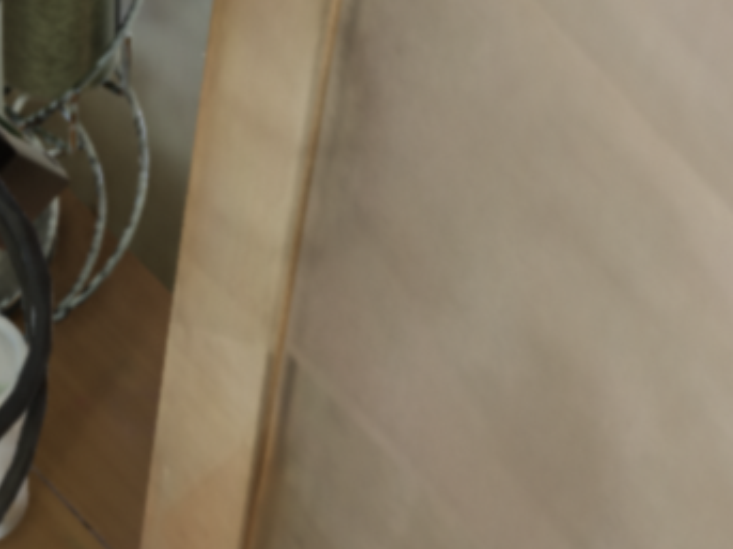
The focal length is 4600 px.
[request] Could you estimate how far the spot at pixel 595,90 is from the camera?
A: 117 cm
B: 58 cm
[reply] A
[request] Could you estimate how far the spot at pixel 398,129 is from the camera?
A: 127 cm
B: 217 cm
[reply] A
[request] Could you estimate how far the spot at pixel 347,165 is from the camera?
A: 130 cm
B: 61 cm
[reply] A
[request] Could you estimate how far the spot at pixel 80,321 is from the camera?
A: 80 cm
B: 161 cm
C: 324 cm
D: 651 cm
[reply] B
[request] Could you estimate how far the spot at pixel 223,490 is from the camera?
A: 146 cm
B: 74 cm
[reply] A
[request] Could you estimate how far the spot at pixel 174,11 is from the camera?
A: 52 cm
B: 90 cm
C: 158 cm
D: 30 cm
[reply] C
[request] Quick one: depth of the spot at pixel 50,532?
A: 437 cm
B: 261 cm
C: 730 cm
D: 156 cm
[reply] D
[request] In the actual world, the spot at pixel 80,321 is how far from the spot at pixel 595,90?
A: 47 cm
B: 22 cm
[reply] A
